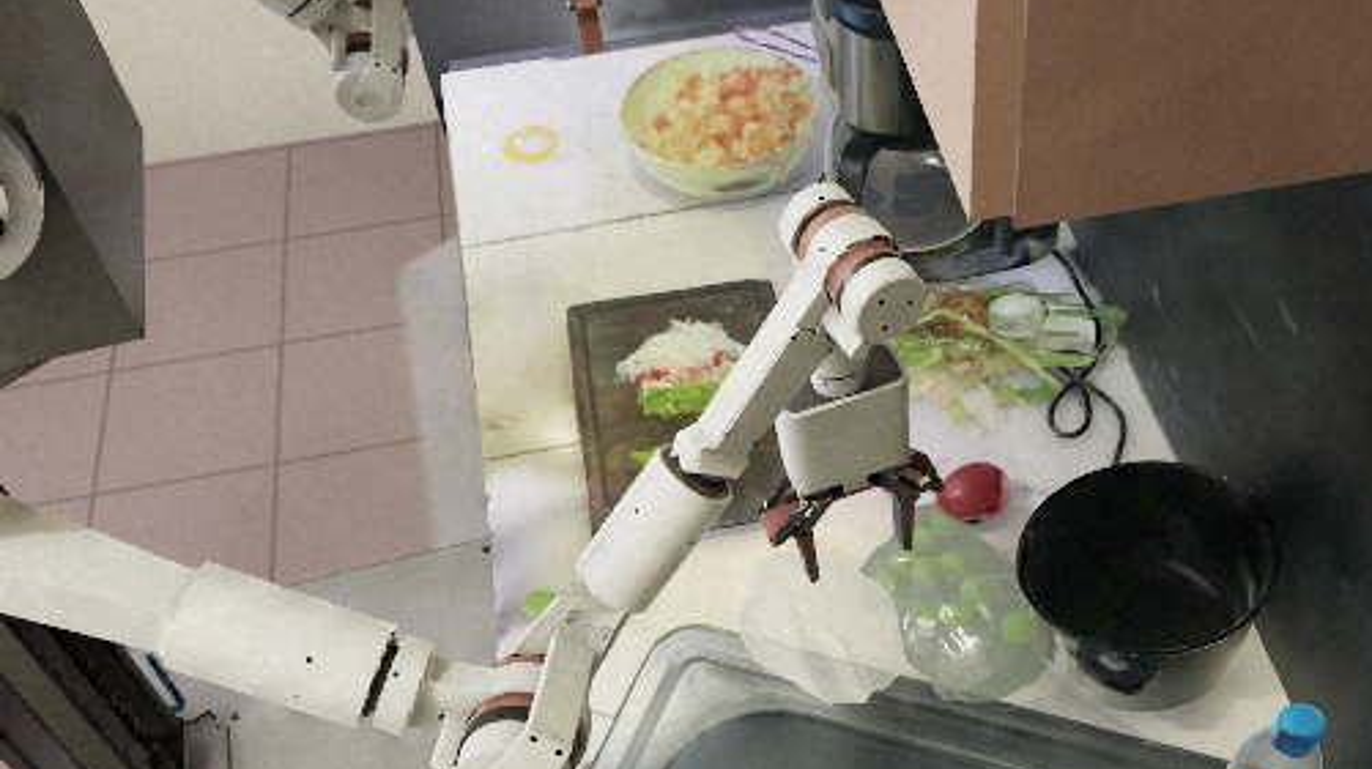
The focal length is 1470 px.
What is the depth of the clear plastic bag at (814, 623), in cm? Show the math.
Real size ≈ 13.4 cm
Opposite edges: (753, 592), (900, 666)
Size in pixels = √((900 - 753)² + (666 - 592)²) = 165 px
Distance from the camera = focal length · real size / size in pixels = 1470 · 13.4 / 165 = 119.4 cm
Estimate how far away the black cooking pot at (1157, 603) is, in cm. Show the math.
Real size ≈ 21.3 cm
Opposite edges: (1081, 695), (1196, 465)
Size in pixels = √((1196 - 1081)² + (695 - 465)²) = 257 px
Distance from the camera = focal length · real size / size in pixels = 1470 · 21.3 / 257 = 121.8 cm
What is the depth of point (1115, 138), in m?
0.576
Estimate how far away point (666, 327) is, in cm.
145.8
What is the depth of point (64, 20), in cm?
108.1
